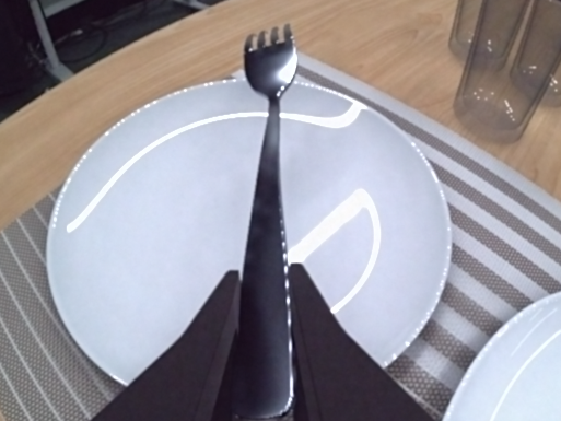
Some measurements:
Ignoring sideways offset, the clear glass seen at (502, 58) is ahead of the fingertips along the gripper's pointing direction by 138 millimetres.
The sideways correction needed to align the end effector with the clear glass seen at (502, 58) is 134 millimetres right.
